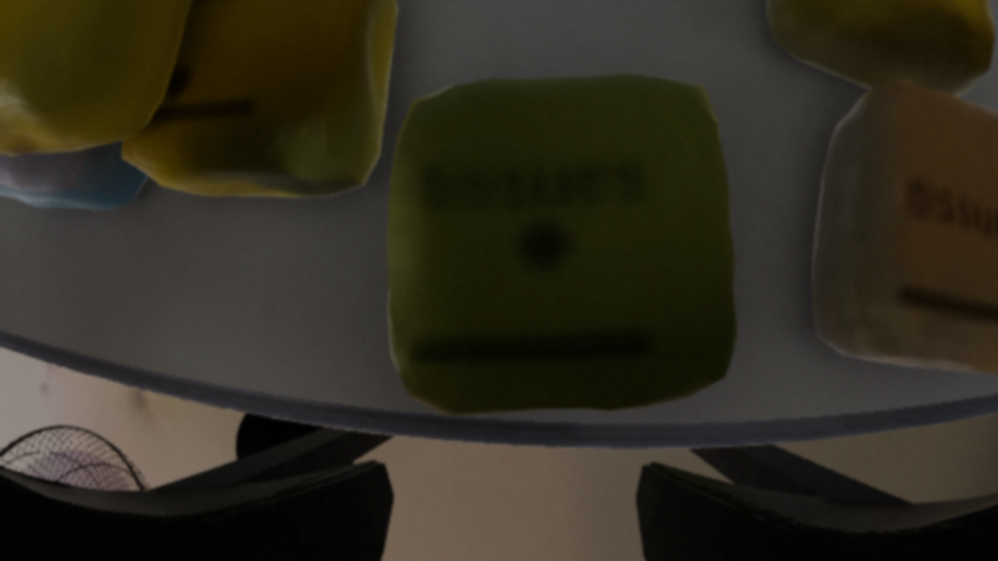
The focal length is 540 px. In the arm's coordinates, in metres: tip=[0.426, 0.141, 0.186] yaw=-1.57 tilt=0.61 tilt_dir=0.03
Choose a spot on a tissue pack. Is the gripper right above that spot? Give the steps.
Tissue pack: pixel (556, 270)
Going straight down, the gripper lands at: (528, 398)
Error right in the image ≈ 0.010 m
Error up in the image ≈ 0.042 m
Image right, in the arm's axes = (cos(yaw), sin(yaw)) = (cos(-1.57), sin(-1.57)) = (0.001, -1.000)
Image up, in the arm's axes = (-sin(yaw), cos(yaw)) = (1.000, 0.001)
Move = error right × image right + error up × image up = 0.010 × (0.001, -1.000) + 0.042 × (1.000, 0.001) = (0.042, -0.010) m
Target = tip + move = (0.426, 0.141) + (0.042, -0.010) = (0.468, 0.131) m
Distance to move = √(0.042² + (-0.010)²) = 0.043 m
Lined up (within 0.02 m)? 0.043 ≥ 0.02, so no
